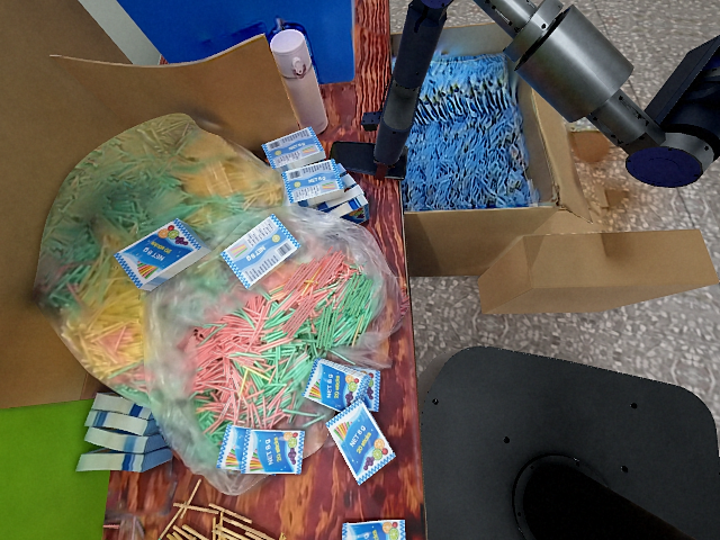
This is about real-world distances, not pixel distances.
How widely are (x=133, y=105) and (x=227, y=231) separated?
32.9 cm

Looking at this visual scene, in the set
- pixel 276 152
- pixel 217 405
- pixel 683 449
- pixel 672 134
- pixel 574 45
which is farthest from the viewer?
pixel 683 449

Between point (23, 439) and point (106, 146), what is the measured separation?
47.0cm

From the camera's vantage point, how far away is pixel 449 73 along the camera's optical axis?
2.982 feet

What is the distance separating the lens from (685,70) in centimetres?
35.0

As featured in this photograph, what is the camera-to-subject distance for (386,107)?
431mm

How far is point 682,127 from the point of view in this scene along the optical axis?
1.109ft

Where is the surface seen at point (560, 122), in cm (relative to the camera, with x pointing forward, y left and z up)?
(82.4, -56.2, 41.4)

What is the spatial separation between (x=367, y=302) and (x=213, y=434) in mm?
322

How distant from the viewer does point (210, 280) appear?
46.3cm

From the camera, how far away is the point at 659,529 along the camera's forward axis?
371 mm

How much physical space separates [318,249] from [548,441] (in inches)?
24.71

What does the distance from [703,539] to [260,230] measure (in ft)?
3.258

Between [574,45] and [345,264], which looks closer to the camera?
[574,45]

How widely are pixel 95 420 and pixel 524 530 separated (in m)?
0.796

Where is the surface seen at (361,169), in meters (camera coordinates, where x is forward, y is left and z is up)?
(0.608, -0.003, 0.208)

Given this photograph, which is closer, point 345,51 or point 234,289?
point 234,289

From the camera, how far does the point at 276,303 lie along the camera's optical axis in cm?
50.0

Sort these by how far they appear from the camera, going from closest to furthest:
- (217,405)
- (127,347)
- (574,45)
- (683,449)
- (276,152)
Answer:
(574,45) → (127,347) → (217,405) → (276,152) → (683,449)

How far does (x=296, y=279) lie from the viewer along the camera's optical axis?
502mm

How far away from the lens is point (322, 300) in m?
0.506

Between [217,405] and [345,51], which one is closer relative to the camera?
[217,405]

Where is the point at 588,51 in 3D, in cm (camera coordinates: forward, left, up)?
(30.6, -23.7, 22.7)
